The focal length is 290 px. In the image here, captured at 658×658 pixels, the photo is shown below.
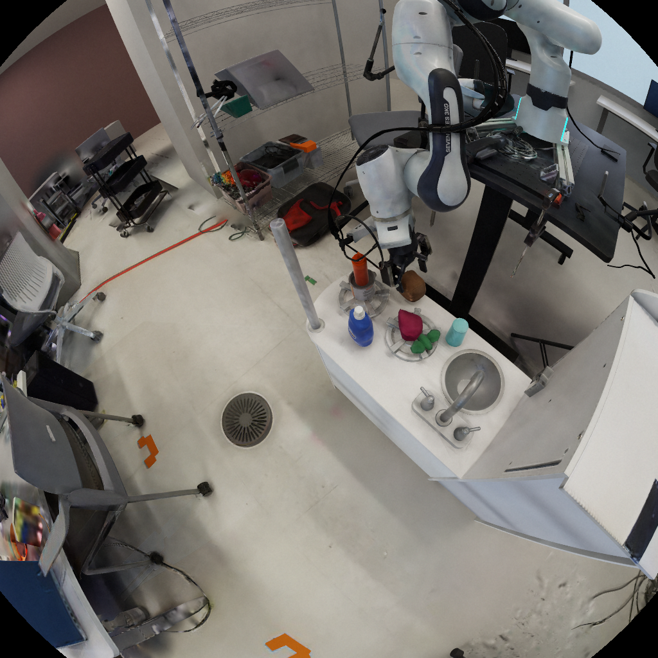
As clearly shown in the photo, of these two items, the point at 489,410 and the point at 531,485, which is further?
the point at 489,410

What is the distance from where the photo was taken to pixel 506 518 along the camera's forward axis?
1.605 feet

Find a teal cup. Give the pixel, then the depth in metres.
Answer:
(455, 335), 0.628 metres

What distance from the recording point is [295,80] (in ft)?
3.512

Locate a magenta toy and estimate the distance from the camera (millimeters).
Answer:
(409, 324), 642 millimeters

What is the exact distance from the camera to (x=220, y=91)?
958 mm

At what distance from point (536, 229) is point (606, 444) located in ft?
1.469

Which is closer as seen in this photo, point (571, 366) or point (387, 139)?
point (571, 366)

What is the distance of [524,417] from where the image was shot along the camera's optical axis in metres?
0.446

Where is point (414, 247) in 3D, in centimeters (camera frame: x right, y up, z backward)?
(18.6, 17.9, -59.8)

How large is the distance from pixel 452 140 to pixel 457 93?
8.6 centimetres

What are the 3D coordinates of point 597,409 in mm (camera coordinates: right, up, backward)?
(286, -85, -205)

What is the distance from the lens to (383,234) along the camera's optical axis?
1.767ft

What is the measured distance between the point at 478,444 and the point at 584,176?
0.774m

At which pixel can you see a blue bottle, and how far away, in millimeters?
(357, 333), 646 millimeters

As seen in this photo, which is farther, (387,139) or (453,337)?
(387,139)

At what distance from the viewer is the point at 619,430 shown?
187 millimetres

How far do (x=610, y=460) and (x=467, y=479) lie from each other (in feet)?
1.130

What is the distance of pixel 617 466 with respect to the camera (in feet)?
0.558

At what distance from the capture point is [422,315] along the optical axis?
70.8 cm
